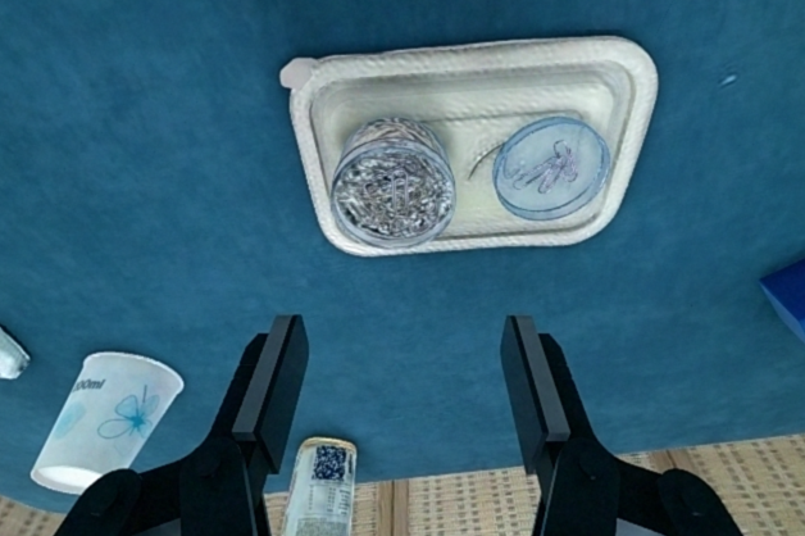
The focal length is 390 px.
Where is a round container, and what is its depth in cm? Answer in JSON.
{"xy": [410, 130], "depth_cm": 18.3}
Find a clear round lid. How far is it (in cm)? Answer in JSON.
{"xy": [528, 144], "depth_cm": 20.5}
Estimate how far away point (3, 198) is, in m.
0.227
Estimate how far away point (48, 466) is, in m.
0.260
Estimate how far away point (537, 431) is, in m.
0.092
